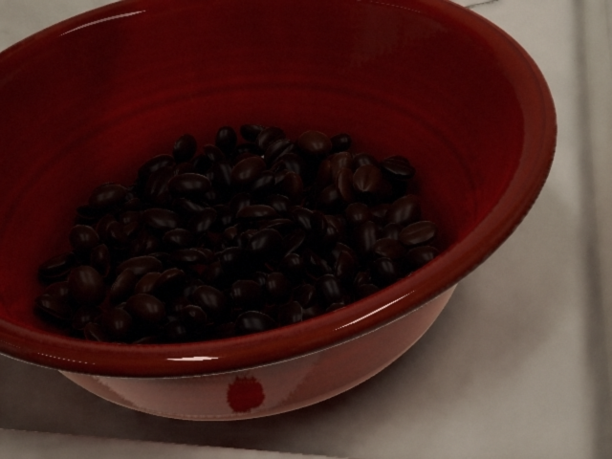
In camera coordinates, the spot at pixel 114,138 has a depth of 314 mm.
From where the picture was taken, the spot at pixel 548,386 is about 253 mm away.
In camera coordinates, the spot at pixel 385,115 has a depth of 307 mm.
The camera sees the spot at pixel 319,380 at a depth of 228 mm.
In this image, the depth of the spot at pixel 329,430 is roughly 248 mm.
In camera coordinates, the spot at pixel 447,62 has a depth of 286 mm.
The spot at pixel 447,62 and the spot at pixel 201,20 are 78 mm apart.
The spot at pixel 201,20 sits 316 mm from the camera.
